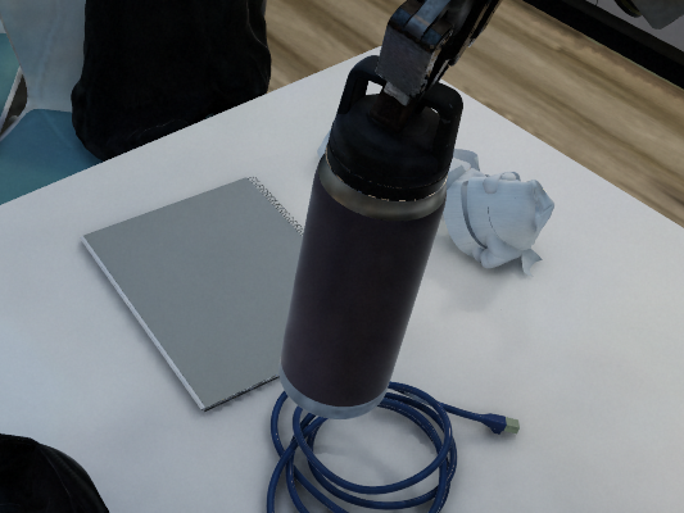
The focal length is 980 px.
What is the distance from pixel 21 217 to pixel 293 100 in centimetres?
38.1

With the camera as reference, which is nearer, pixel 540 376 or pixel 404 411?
pixel 404 411

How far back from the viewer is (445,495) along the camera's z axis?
823mm

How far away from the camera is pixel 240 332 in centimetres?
94.0

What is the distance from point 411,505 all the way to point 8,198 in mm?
929

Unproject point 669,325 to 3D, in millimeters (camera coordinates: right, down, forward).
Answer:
(333, 70, 996)

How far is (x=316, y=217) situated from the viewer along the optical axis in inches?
24.27

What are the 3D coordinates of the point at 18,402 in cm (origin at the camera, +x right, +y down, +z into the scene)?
(-29.0, 13.1, 87.4)

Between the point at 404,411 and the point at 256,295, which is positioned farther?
the point at 256,295

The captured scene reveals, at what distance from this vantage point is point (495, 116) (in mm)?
1257

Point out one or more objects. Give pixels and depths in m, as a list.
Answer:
- notebook [177, 284]: 0.984 m
- dark purple water bottle [345, 278]: 0.623 m
- blue coiled cable [498, 423]: 0.869 m

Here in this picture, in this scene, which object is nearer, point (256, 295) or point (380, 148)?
point (380, 148)

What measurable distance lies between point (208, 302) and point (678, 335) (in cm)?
47.2

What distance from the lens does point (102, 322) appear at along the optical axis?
0.952m

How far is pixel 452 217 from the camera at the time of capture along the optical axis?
3.378 ft

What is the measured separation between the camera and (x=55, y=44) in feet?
5.286

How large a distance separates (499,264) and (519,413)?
0.189 m

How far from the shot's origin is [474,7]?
503 mm
